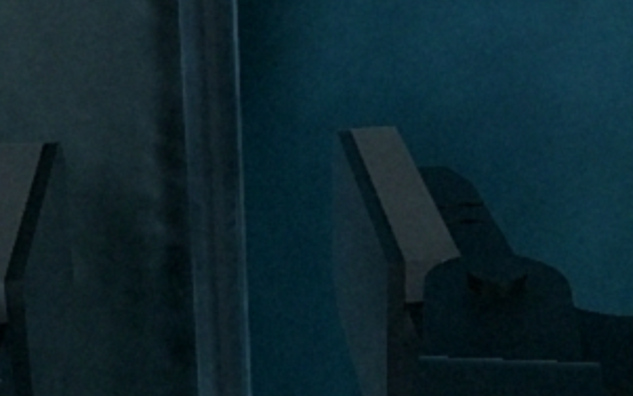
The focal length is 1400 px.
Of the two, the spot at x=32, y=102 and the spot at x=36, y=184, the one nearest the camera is the spot at x=36, y=184.
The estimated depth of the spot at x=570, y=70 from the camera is 180 millimeters.
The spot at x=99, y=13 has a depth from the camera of 171 millimeters.
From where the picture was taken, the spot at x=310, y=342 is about 195 millimeters away.
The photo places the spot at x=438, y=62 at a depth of 179 millimeters.
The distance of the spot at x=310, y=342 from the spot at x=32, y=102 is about 51 millimeters.
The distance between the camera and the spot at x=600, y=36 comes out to 178 millimeters.
